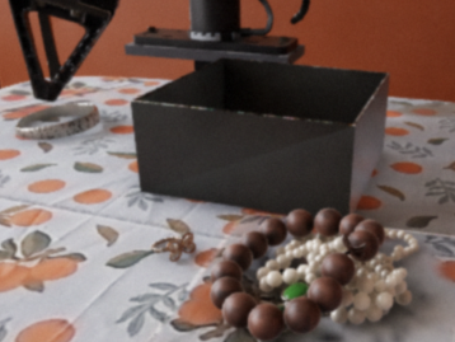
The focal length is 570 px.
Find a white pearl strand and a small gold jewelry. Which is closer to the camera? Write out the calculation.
White pearl strand: at (376, 303), depth ≈ 23.6 cm
Small gold jewelry: at (173, 247), depth ≈ 27.7 cm
Comparison: 23.6 < 27.7
Closer: white pearl strand
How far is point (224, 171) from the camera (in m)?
0.325
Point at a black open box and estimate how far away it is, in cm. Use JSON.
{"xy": [211, 116], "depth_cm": 31.3}
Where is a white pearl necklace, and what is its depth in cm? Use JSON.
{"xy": [402, 251], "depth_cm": 27.9}
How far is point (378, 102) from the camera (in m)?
0.366
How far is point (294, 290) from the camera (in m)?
0.248
